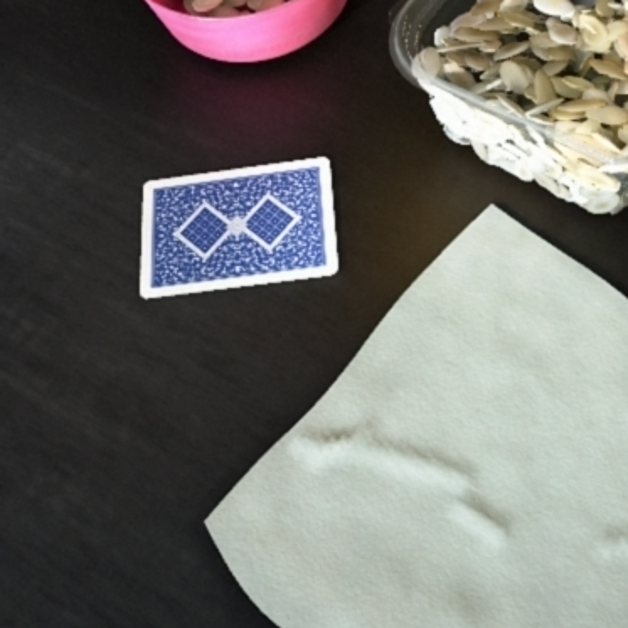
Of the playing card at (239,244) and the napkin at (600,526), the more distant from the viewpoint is the playing card.
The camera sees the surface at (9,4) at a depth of 597 mm.
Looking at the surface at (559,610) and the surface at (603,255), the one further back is the surface at (603,255).
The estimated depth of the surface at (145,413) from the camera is 469 mm.
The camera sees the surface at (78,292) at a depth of 502 mm.
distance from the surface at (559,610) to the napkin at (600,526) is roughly 34 mm
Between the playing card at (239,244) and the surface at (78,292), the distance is 75 mm.
